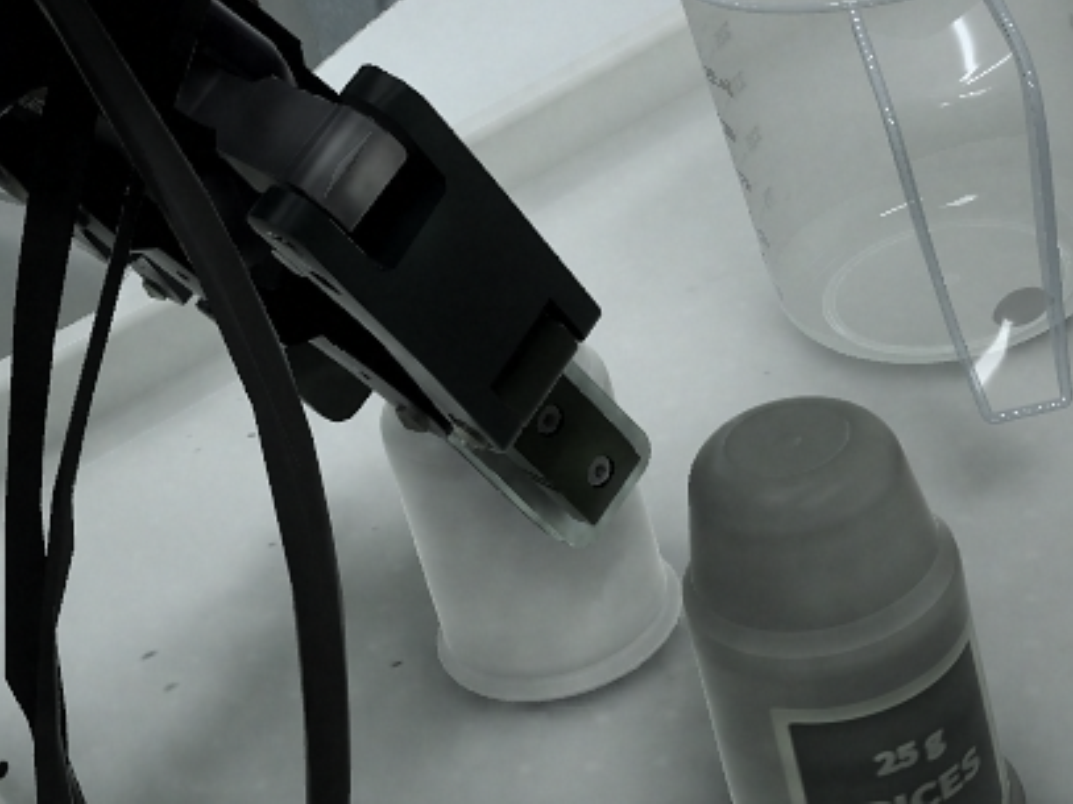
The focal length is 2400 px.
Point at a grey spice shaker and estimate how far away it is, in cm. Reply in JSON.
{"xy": [831, 660], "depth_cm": 32.5}
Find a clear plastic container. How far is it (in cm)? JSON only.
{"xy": [913, 98], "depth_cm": 40.4}
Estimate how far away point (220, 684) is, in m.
0.44
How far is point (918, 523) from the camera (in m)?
0.33
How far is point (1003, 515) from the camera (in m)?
0.42
